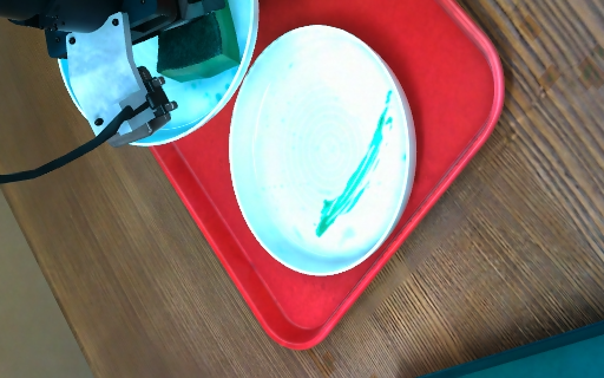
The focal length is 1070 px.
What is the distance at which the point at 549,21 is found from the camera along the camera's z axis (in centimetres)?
66.9

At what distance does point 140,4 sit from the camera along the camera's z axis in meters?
0.660

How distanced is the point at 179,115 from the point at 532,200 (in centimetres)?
26.2

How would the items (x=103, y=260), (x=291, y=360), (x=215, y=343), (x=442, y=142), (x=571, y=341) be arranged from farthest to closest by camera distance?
(x=103, y=260), (x=215, y=343), (x=291, y=360), (x=442, y=142), (x=571, y=341)

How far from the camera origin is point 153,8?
0.654m

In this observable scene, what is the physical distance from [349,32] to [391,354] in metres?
0.237

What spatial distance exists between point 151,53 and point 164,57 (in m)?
0.040

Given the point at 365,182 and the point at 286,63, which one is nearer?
the point at 365,182

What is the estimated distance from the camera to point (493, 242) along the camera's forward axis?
706 millimetres

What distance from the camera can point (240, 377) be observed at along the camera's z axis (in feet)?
2.927

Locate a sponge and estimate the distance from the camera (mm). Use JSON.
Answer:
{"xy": [216, 32], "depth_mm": 733}

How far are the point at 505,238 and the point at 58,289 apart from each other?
54.5cm

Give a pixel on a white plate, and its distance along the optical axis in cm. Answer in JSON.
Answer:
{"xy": [334, 112], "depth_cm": 79.4}

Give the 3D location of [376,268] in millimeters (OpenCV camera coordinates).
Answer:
(53, 56, 755)

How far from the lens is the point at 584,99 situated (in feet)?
2.147

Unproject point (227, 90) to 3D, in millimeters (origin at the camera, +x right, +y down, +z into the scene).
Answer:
(-53, -70, 756)

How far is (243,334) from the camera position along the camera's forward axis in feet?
2.909

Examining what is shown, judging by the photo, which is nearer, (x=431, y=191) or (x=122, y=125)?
(x=122, y=125)

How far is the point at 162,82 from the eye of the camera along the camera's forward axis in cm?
66.8
